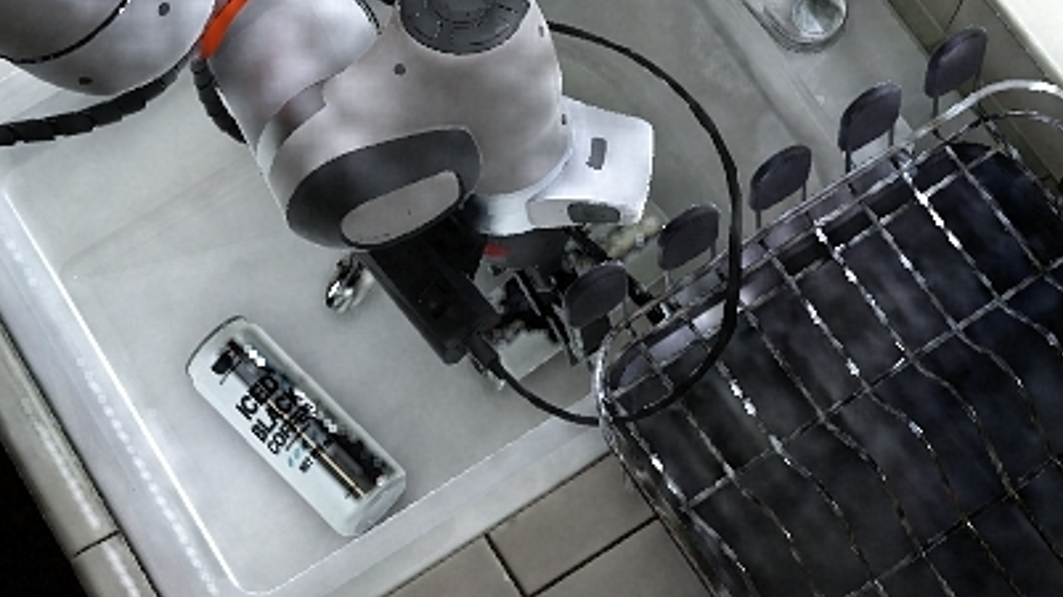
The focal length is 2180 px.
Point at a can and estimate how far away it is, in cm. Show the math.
Position in the image: (223, 378)
Endpoints: (206, 336), (384, 514)
Span in the image = √((384 − 206)² + (514 − 336)²) = 252 px
True span ≈ 16.5 cm
Distance from the camera = focal length × true span ÷ span in the image = 2180 × 16.5 ÷ 252 = 142.7 cm
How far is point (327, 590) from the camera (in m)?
1.23
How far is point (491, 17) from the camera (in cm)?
117.4
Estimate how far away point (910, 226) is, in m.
1.28
